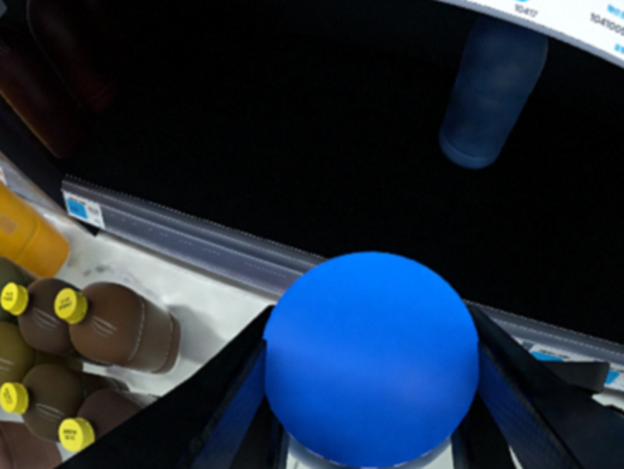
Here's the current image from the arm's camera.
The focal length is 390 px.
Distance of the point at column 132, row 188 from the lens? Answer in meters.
That's 0.481 meters.
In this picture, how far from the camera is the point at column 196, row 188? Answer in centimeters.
Somewhere near 47.1 centimeters.
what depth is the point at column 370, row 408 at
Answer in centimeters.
Roughly 6.3 centimeters.
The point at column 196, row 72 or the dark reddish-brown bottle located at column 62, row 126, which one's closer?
The dark reddish-brown bottle located at column 62, row 126 is nearer.
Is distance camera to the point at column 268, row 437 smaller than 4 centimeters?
no
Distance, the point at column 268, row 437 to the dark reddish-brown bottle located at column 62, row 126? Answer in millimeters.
I'd say 556 millimeters.
